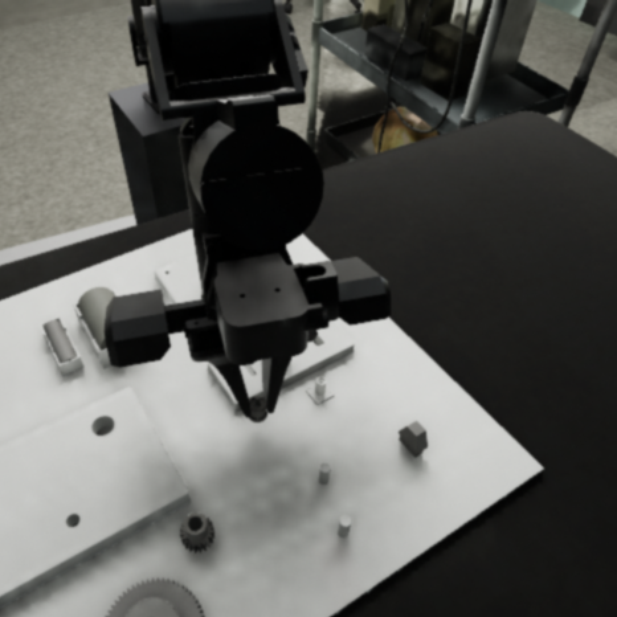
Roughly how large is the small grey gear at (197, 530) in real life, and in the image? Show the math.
Physical size ≈ 2.7 cm
Opposite edges: (197, 512), (197, 552)
Apparent size = 552 − 512 = 40 px
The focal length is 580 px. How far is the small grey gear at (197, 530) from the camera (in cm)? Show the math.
Depth = focal length × physical size ÷ apparent size = 580 × 2.7 ÷ 40 = 39.1 cm
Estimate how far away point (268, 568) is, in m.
0.374
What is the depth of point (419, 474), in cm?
41.7
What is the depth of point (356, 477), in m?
0.416
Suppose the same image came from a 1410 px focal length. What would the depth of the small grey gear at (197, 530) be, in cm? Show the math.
Depth = focal length × physical size ÷ apparent size = 1410 × 2.7 ÷ 40 = 95.2 cm
